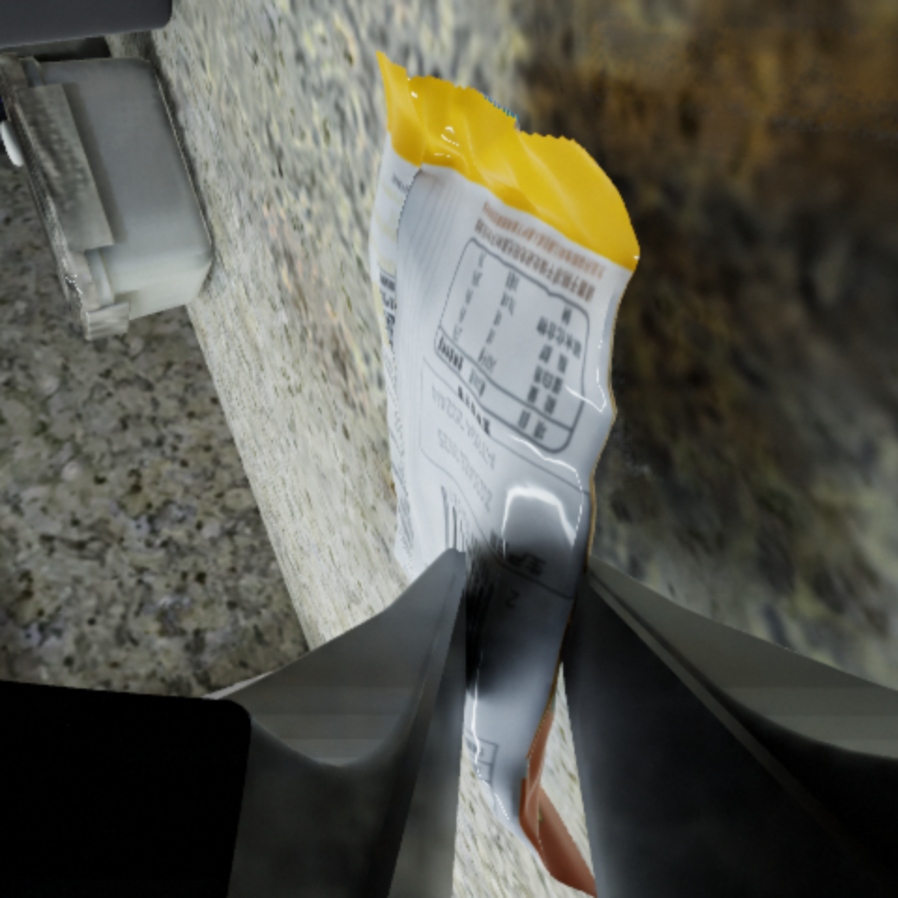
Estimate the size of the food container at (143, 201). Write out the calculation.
Actual size ≈ 12.9 cm
Edge pixels: (64, 61), (148, 313)
Apparent size = √((148 − 64)² + (313 − 61)²) = 266 px
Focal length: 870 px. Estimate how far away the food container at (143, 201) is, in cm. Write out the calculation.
Depth = focal length × actual size / apparent size = 870 × 12.9 / 266 = 42.2 cm
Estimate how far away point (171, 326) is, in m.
0.58
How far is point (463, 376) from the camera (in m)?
0.11
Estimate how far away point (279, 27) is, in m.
0.25
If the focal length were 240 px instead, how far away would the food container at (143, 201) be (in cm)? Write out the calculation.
Depth = focal length × actual size / apparent size = 240 × 12.9 / 266 = 11.6 cm
